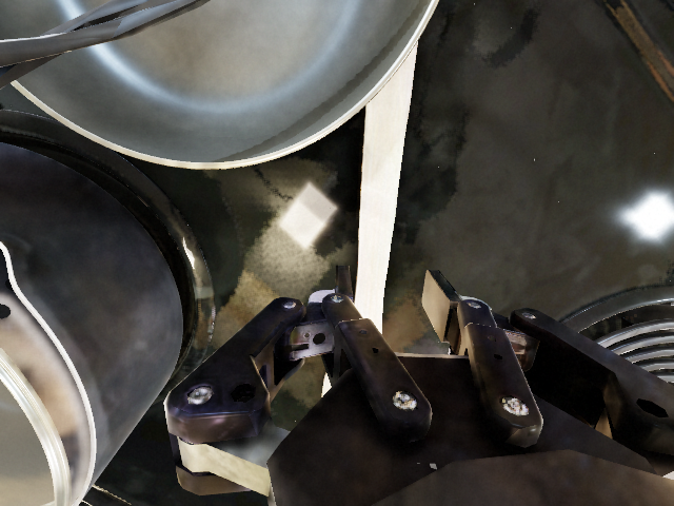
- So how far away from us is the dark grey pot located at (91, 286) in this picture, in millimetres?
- The dark grey pot located at (91, 286) sits 133 mm from the camera.
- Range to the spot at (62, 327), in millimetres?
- From the viewpoint of this photo, the spot at (62, 327) is 116 mm away.
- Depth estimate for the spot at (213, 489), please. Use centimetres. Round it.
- The distance between the lens and the spot at (213, 489) is 8 cm.
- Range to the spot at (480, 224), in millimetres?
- In camera coordinates, the spot at (480, 224) has a depth of 206 mm.
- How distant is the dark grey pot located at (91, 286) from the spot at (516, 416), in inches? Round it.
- The direct distance between the spot at (516, 416) and the dark grey pot located at (91, 286) works out to 6 in.
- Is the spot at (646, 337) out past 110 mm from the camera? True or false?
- True
